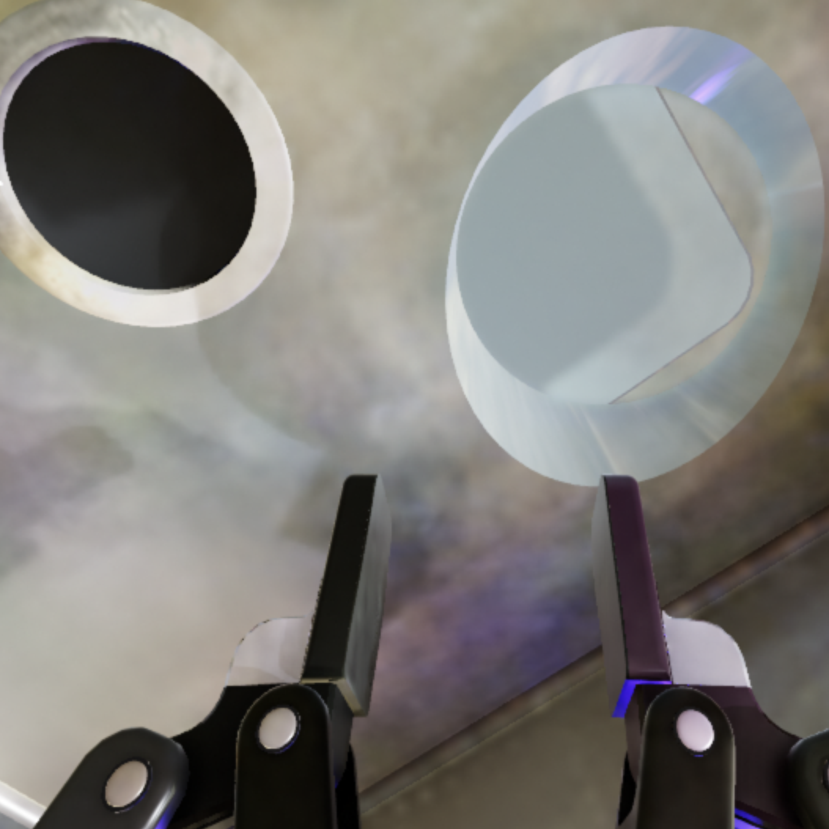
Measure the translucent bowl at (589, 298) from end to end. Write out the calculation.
Real size ≈ 14.4 cm
Edge pixels: (528, 468), (740, 44)
Size in the image = √((740 − 528)² + (468 − 44)²) = 474 px
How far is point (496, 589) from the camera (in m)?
0.265
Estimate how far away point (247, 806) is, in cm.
7.4
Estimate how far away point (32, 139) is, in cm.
19.9
